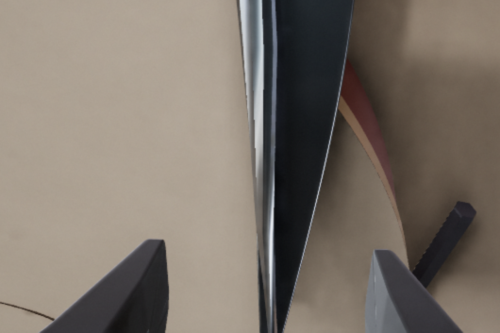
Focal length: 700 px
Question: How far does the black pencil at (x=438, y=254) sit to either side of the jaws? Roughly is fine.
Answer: Roughly 2 in right for the black pencil at (x=438, y=254).

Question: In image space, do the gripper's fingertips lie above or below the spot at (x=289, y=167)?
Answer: In the picture, the gripper's fingertips are below the spot at (x=289, y=167).

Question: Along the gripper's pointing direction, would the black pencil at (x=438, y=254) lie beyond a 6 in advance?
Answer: No.

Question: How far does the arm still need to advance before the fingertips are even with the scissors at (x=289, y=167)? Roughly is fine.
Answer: Approx. 1 in.

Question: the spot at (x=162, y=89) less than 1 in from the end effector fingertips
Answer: No.

